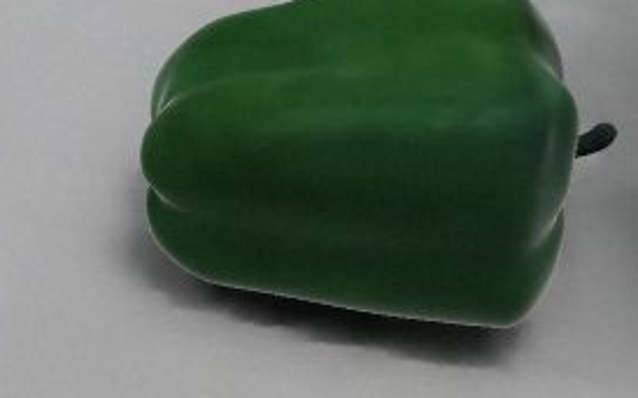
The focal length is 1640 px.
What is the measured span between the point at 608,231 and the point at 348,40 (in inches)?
3.85

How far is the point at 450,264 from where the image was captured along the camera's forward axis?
343 millimetres

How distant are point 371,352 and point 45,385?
7.2cm

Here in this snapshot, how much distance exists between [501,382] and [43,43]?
0.153 metres

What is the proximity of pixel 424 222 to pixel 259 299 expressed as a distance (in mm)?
56

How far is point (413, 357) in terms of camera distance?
367 mm

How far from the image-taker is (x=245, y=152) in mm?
333

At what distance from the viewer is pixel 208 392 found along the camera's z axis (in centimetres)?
35.1

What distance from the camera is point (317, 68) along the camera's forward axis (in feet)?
1.124

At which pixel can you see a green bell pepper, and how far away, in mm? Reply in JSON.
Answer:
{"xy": [322, 110], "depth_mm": 330}

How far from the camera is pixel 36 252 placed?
37.3 cm

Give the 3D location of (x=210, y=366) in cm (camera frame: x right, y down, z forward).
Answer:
(-2.3, 3.6, 35.6)

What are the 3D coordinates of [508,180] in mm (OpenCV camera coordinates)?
(38, -4, 329)

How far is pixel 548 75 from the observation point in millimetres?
341

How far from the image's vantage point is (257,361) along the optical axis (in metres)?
0.359
